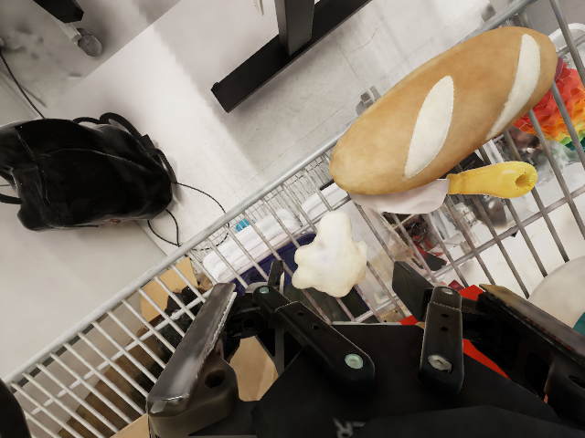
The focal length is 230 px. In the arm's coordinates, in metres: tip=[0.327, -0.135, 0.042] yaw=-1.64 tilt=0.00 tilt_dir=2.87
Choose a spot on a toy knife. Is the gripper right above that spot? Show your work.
Toy knife: pixel (414, 202)
Going straight down, the gripper lands at: (329, 254)
Offset right in the image ≈ 0.064 m
Offset up in the image ≈ 0.047 m
Image right, in the arm's axes = (cos(yaw), sin(yaw)) = (cos(-1.64), sin(-1.64)) = (-0.069, -0.998)
Image up, in the arm's axes = (-sin(yaw), cos(yaw)) = (0.998, -0.069)
Move = offset right × image right + offset up × image up = 0.064 × (-0.069, -0.998) + 0.047 × (0.998, -0.069) = (0.042, -0.067) m
Target = tip + move = (0.327, -0.135) + (0.042, -0.067) = (0.369, -0.202) m
Length of the move = √(0.042² + (-0.067)²) = 0.079 m
Lined up (within 0.02 m)? 0.079 ≥ 0.02, so no
